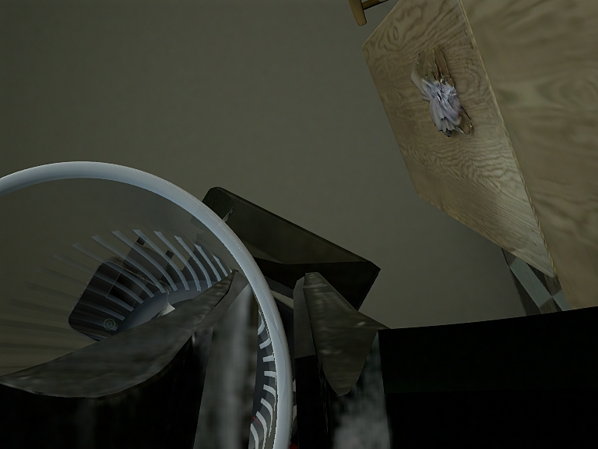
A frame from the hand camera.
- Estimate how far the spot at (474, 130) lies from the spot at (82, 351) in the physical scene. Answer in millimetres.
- About 1143 mm
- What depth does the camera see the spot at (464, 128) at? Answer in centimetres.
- About 111.9 cm
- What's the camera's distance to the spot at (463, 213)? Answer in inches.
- About 59.8 in
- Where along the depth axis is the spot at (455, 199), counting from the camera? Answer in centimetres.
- About 154.3 cm
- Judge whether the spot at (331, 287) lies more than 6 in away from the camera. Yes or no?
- No
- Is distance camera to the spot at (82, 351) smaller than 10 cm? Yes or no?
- Yes
